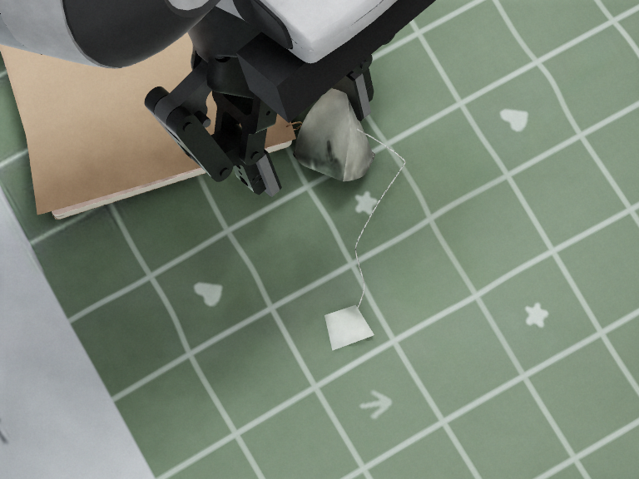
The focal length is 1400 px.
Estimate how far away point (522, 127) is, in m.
0.755
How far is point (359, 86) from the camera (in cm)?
71.0
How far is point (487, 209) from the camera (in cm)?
74.4
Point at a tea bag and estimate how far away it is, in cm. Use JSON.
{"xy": [330, 143], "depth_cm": 72.9}
